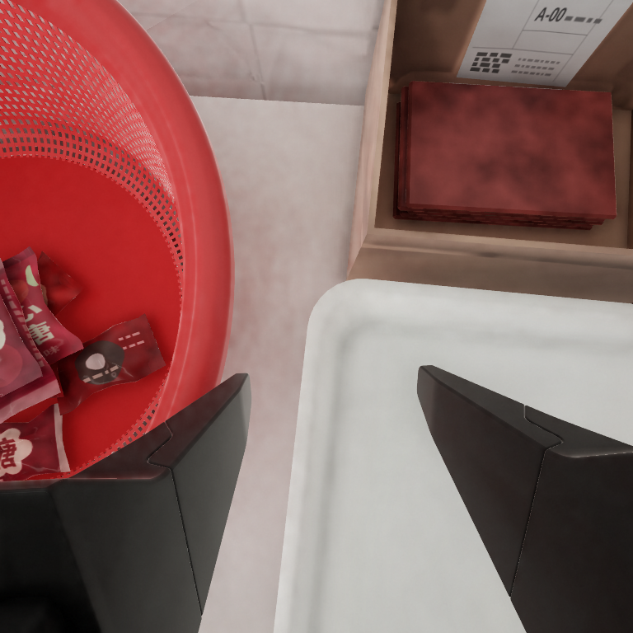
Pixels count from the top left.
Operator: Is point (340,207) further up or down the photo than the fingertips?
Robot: up
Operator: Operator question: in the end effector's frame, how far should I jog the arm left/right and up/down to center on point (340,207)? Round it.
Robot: 2 centimeters right; 5 centimeters up
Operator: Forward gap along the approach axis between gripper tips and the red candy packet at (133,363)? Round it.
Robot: approx. 11 centimeters
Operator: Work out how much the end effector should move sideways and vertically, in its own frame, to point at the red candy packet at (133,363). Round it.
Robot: 12 centimeters left; 5 centimeters down
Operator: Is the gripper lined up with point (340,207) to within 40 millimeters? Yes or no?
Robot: no
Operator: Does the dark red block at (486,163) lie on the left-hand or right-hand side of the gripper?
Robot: right
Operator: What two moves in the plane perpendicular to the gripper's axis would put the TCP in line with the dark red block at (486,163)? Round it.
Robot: 11 centimeters right; 8 centimeters up
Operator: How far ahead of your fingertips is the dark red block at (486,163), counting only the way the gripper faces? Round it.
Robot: approx. 15 centimeters
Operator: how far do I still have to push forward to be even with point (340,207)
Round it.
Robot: approx. 17 centimeters
